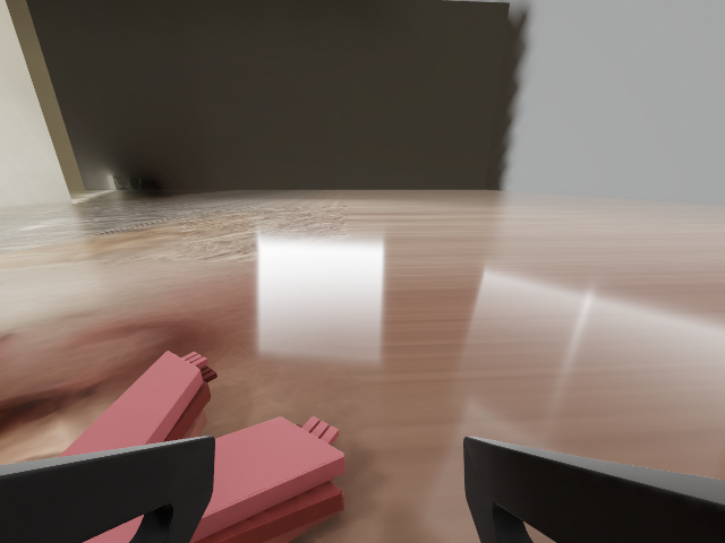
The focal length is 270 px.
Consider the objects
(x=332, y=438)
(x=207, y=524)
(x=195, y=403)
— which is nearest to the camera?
(x=207, y=524)

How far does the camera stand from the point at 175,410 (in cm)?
15.1

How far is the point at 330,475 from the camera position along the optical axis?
122 millimetres

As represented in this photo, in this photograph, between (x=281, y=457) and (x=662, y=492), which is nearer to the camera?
(x=662, y=492)

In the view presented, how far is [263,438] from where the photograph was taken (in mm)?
130

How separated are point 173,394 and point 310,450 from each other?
9.3 centimetres

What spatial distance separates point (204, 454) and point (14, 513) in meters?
0.037

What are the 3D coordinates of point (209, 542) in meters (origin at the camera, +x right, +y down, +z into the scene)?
(-0.058, 0.103, 0.102)

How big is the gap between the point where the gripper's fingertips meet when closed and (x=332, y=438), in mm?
77

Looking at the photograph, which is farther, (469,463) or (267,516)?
(267,516)

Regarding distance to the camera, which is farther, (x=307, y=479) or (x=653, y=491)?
(x=307, y=479)

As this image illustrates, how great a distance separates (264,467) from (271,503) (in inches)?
0.52

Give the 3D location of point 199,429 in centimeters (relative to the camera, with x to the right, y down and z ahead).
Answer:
(-11.0, 10.7, 18.2)

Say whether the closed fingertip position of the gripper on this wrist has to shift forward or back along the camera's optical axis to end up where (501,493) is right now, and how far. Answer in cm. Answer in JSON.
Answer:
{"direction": "back", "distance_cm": 1.8}

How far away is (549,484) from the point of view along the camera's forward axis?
0.122ft

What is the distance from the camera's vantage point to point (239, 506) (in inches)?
4.15

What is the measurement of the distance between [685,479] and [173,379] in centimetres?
21.2

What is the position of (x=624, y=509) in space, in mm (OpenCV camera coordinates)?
(26, 24, 27)

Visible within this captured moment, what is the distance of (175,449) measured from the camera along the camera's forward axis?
0.172ft

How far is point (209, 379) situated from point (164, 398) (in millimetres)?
40

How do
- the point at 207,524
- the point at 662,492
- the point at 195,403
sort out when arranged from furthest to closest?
the point at 195,403 > the point at 207,524 > the point at 662,492

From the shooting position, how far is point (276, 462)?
0.119 metres

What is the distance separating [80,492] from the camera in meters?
0.036

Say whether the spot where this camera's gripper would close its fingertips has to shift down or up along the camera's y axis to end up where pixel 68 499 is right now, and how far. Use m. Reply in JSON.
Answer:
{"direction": "up", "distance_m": 0.019}

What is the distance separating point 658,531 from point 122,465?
6.6cm

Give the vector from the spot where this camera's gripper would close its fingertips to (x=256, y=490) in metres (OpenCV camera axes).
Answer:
(-0.037, 0.040, 0.042)

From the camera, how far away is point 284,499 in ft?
0.375
